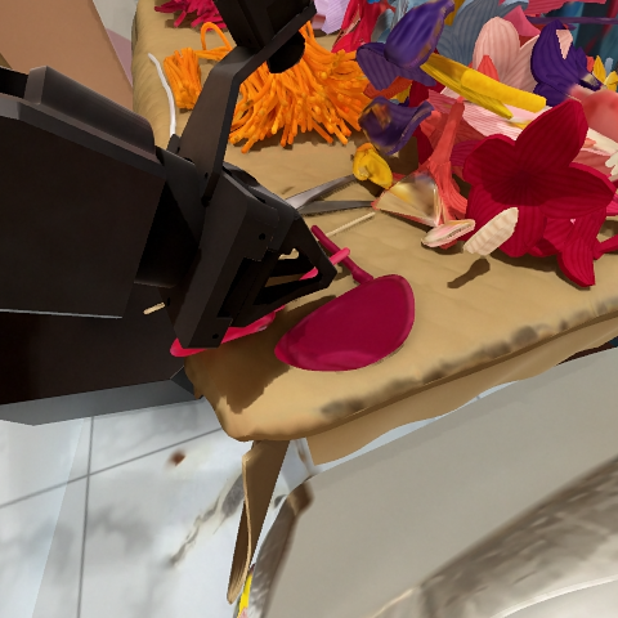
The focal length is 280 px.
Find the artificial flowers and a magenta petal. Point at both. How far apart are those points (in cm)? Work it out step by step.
Artificial flowers: pixel (533, 107), depth ≈ 21.1 cm
Magenta petal: pixel (366, 326), depth ≈ 19.4 cm
Offset in the image plane ≈ 21.1 cm
Depth offset = 21.1 - 19.4 = 1.7 cm
Straight-line distance = √(offset in the image plane² + depth offset²) = √(21.1² + 1.7²) = 21.2 cm
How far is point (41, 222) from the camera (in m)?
0.072
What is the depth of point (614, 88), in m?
0.235
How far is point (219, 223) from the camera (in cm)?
9.9
